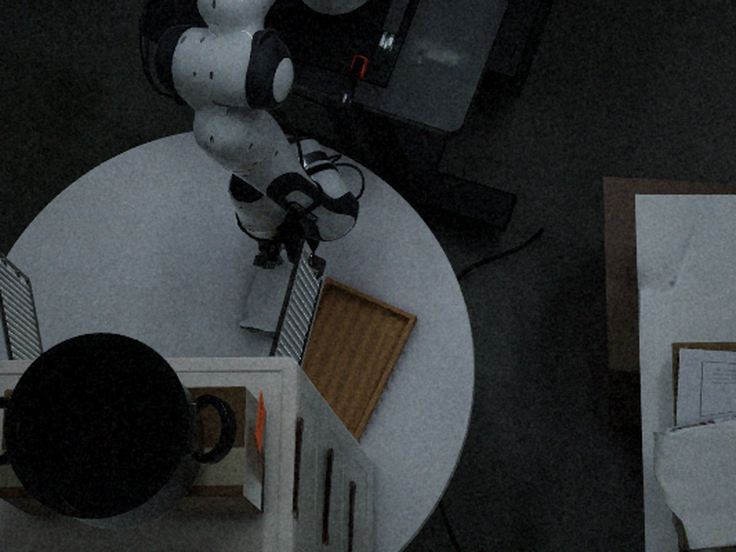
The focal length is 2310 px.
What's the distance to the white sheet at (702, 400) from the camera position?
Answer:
The white sheet at (702, 400) lies at roughly 388 cm from the camera.
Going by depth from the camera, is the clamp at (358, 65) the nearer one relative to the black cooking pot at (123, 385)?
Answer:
no
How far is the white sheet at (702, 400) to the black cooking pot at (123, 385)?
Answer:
The white sheet at (702, 400) and the black cooking pot at (123, 385) are 118 cm apart.
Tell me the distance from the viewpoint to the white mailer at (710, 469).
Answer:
Looking through the camera, the white mailer at (710, 469) is about 384 cm away.
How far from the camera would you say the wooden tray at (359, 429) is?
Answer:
From the viewpoint of this photo, the wooden tray at (359, 429) is 402 cm away.
